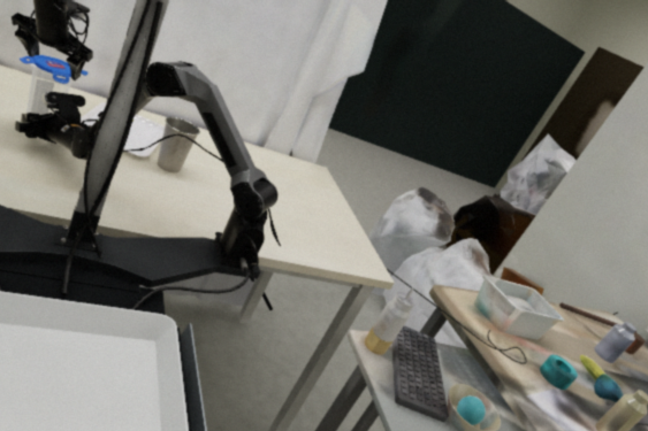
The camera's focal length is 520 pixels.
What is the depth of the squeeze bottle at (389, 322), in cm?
132.1
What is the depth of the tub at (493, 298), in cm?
156.0
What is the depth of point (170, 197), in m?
1.280
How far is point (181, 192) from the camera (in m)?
1.321
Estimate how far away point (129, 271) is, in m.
0.932
